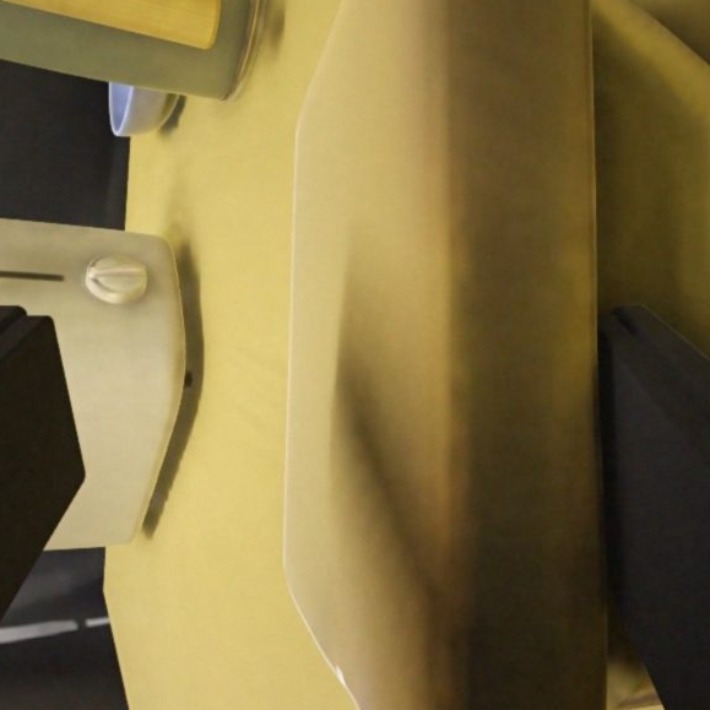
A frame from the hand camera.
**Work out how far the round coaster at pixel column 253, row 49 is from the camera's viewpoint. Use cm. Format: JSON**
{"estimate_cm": 31.1}

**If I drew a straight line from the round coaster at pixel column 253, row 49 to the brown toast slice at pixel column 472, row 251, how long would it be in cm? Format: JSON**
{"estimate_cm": 28.3}

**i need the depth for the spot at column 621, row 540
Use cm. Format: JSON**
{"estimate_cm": 6.6}

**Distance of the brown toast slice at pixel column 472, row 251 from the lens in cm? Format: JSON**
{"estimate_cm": 6.5}

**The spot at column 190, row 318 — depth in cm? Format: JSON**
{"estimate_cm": 41.6}

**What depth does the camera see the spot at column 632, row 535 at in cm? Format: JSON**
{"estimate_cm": 6.3}

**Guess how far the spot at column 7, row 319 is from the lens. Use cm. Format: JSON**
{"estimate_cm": 7.3}

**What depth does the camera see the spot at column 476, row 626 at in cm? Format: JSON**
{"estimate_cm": 6.1}

